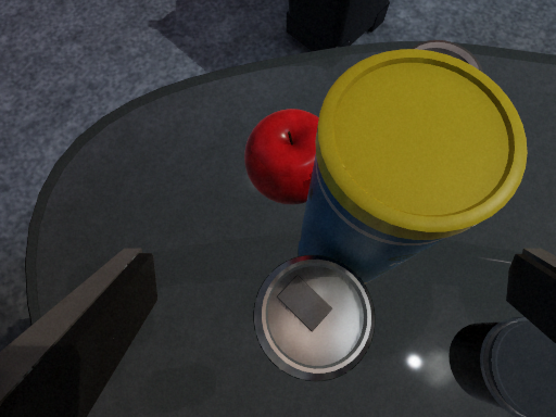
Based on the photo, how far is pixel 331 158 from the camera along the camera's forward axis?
118 millimetres

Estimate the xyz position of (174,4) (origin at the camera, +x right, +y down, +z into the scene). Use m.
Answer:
(-0.253, -0.496, 0.896)

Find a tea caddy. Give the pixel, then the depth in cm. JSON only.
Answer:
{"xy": [443, 135], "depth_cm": 12.1}

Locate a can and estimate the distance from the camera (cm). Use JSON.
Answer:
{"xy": [324, 341], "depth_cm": 16.2}

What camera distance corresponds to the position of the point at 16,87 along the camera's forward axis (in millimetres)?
824

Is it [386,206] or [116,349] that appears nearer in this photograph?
[116,349]

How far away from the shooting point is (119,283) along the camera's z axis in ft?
0.23

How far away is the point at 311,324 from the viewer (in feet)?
0.54

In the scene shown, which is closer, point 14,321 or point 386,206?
point 386,206

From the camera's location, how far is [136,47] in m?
0.86

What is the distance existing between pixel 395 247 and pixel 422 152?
37mm

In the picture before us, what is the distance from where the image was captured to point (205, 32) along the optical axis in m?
0.87

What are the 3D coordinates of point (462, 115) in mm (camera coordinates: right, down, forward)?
(62, -31, 124)

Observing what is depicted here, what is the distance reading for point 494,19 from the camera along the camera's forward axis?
873mm

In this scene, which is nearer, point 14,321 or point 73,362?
point 73,362

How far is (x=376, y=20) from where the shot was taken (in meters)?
0.83

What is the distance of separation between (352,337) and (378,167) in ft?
0.27

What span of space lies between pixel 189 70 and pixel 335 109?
2.610 feet

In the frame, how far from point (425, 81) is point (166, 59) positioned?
835 mm
